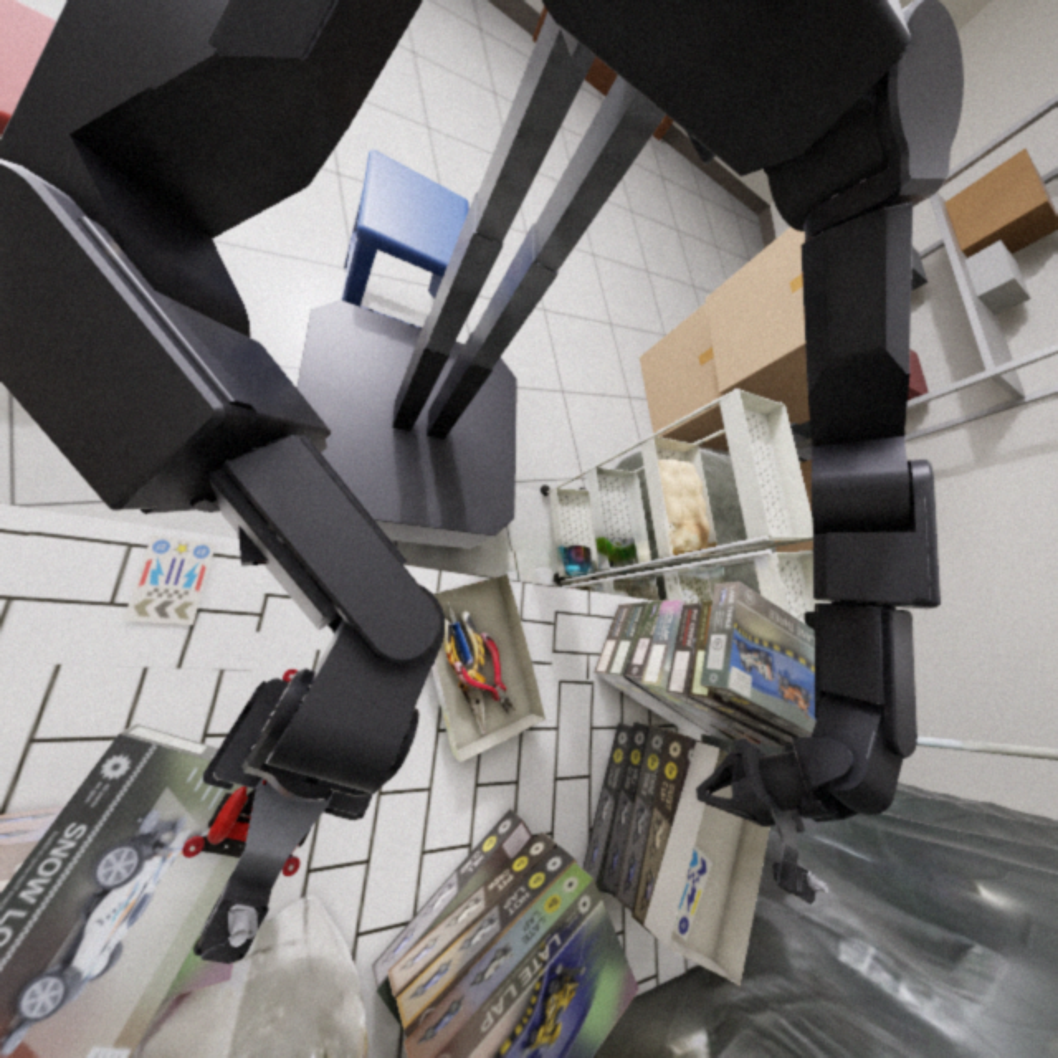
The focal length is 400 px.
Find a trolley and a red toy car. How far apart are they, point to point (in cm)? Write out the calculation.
Trolley: pixel (751, 419), depth ≈ 97.4 cm
Red toy car: pixel (230, 810), depth ≈ 31.4 cm
Gap across the image ≈ 92.0 cm
Depth gap = 97.4 - 31.4 = 66.0 cm
Straight-line distance = sqrt(gap across the image^2 + depth gap^2) = sqrt(92.0^2 + 66.0^2) = 113.2 cm
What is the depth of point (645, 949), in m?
0.65
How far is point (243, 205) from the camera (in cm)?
26.6
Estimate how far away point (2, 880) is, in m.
0.31
